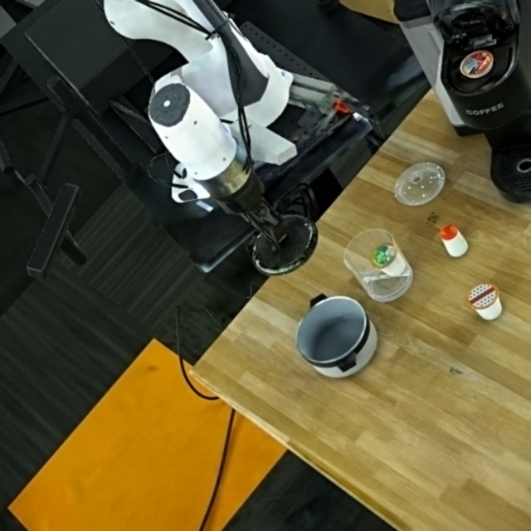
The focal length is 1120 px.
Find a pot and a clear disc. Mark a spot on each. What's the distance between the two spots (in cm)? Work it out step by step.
Pot: at (348, 338), depth ≈ 187.1 cm
Clear disc: at (416, 182), depth ≈ 196.4 cm
Difference in the image plane ≈ 29.5 cm
Depth difference = 196.4 - 187.1 = 9.3 cm
Distance = √(difference in the image plane² + depth difference²) = √(29.5² + 9.3²) = 30.9 cm
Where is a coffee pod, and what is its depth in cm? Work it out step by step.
Pixel: (487, 299)
Edges: (473, 286), (500, 313)
Apparent size = √((500 - 473)² + (313 - 286)²) = 38 px
Real size ≈ 6.0 cm
Distance from the camera = focal length · real size / apparent size = 1120 · 6.0 / 38 = 176.8 cm
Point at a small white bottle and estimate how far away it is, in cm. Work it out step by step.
Pixel: (451, 245)
Edges: (447, 250), (464, 239)
Apparent size = √((464 - 447)² + (250 - 239)²) = 20 px
Real size ≈ 3.3 cm
Distance from the camera = focal length · real size / apparent size = 1120 · 3.3 / 20 = 184.8 cm
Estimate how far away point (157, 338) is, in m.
3.15
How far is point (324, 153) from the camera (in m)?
2.14
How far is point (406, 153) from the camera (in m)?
2.06
